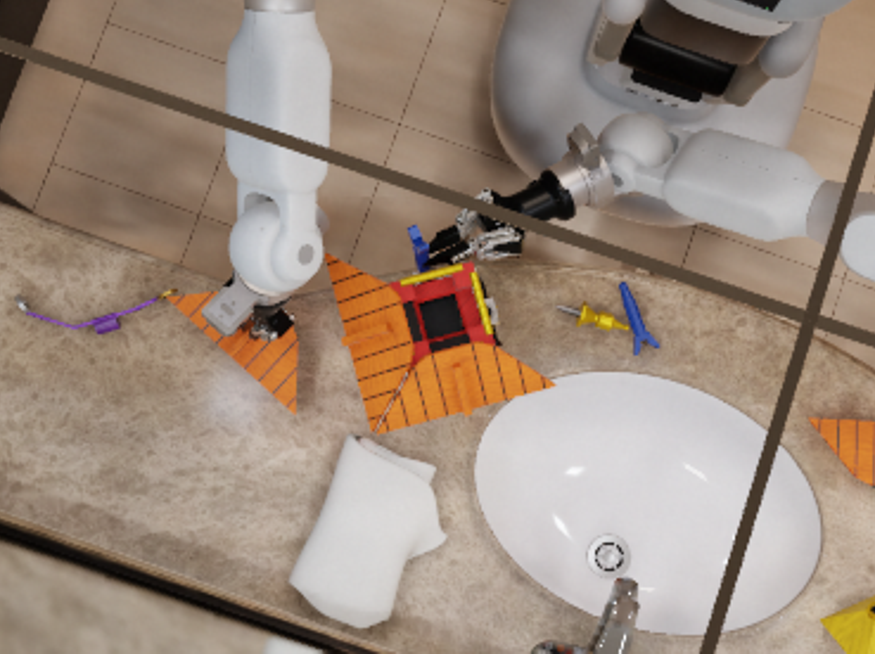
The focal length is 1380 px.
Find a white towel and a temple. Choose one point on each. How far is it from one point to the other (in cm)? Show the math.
White towel: pixel (335, 555), depth: about 174.5 cm
Temple: pixel (397, 342), depth: about 161.4 cm
Offset in the image plane: about 28.4 cm
Depth offset = 174.5 - 161.4 = 13.1 cm
Total distance = sqrt(offset in the image plane^2 + depth offset^2) = sqrt(28.4^2 + 13.1^2) = 31.3 cm
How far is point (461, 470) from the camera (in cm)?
181.4
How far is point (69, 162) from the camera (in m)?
2.67
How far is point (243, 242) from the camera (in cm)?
143.5
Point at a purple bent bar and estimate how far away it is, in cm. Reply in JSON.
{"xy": [110, 321], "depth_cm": 180.6}
